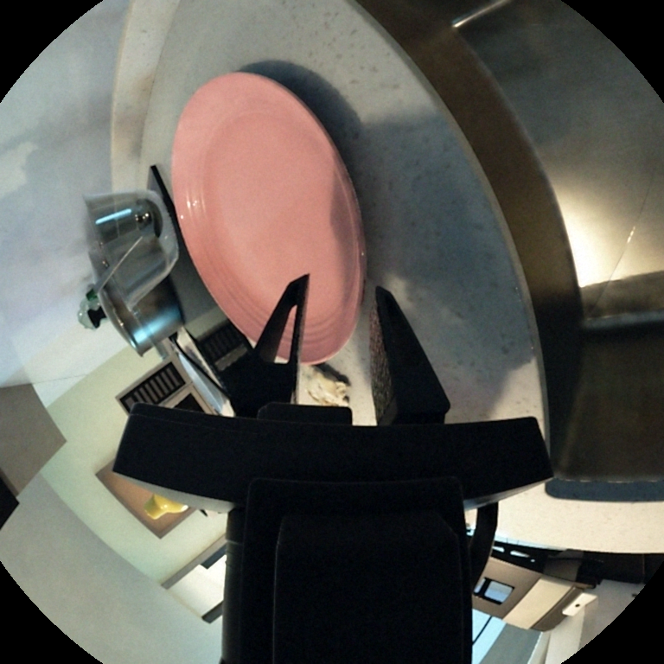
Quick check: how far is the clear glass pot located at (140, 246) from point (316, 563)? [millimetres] 323 mm
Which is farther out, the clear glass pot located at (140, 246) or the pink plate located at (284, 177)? the clear glass pot
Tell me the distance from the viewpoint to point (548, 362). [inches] 4.8 in
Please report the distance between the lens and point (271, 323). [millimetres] 92 mm
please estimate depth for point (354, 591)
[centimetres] 2.3 cm
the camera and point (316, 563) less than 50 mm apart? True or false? true
